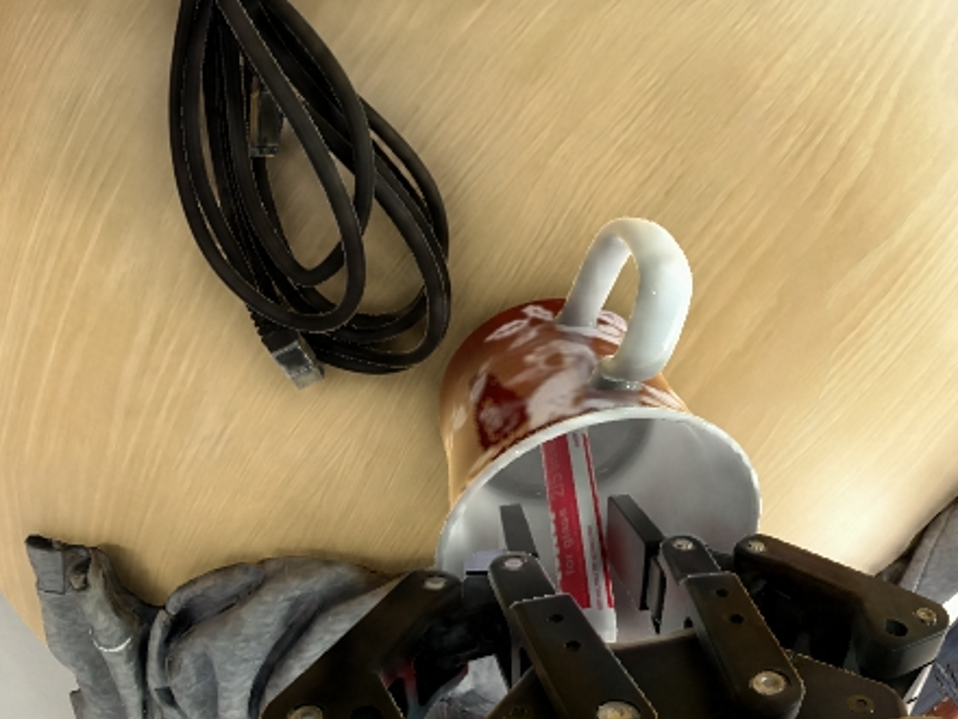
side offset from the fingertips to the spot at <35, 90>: Left: 8.3 inches
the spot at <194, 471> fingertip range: 6.7 inches
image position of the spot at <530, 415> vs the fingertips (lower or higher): Higher
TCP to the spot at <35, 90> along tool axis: 0.5 inches
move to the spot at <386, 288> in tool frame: Left: 2.4 inches; up: 3.0 inches; forward: 1.7 inches
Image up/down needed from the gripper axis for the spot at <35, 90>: Up
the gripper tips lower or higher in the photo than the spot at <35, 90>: Lower
